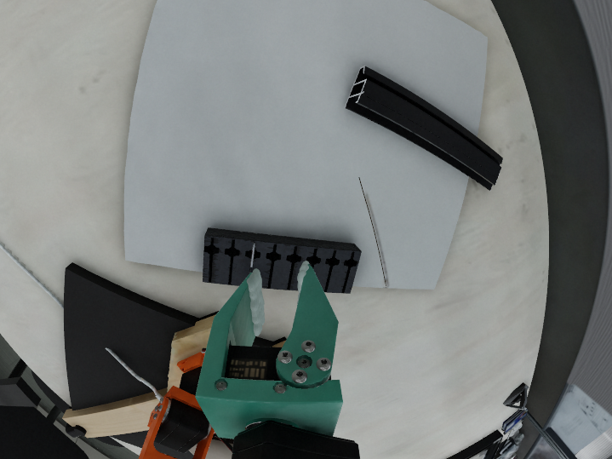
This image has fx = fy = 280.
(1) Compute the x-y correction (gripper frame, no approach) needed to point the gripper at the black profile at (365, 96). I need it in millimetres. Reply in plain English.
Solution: The in-plane displacement from the gripper axis to the black profile at (365, 96) amounts to 47 millimetres to the right and 106 millimetres up.
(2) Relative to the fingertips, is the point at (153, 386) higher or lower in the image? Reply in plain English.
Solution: The point at (153, 386) is lower in the image.
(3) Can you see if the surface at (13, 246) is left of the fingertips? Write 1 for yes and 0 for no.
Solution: 1
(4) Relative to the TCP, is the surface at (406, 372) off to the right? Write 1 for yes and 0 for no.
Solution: 1
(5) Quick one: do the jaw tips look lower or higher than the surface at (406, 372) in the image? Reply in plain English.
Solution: The jaw tips are higher in the image.
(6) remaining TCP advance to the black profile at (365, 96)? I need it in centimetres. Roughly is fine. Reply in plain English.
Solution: The along-axis distance from the fingertips to the black profile at (365, 96) works out to 6 centimetres.
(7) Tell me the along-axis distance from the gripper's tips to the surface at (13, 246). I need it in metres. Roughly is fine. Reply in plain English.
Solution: In the gripper's forward direction, the gap from the tips to the surface at (13, 246) measures 0.04 metres.
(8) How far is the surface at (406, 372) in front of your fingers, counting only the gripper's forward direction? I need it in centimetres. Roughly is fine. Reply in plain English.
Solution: Depth-wise, along the approach, the surface at (406, 372) lies in front of the fingers by 7 centimetres.
